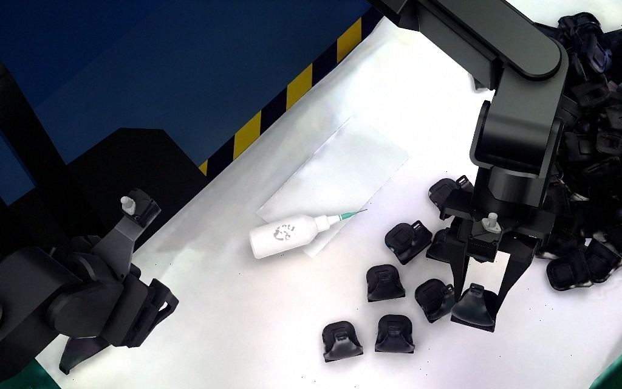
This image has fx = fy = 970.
In camera coordinates, the white glue bottle at (291,226) has a depth of 1.10 m.
Side to side, the width of the white glue bottle at (291,226) is about 0.03 m.
Judging from the image, the white glue bottle at (291,226) is about 0.08 m long.
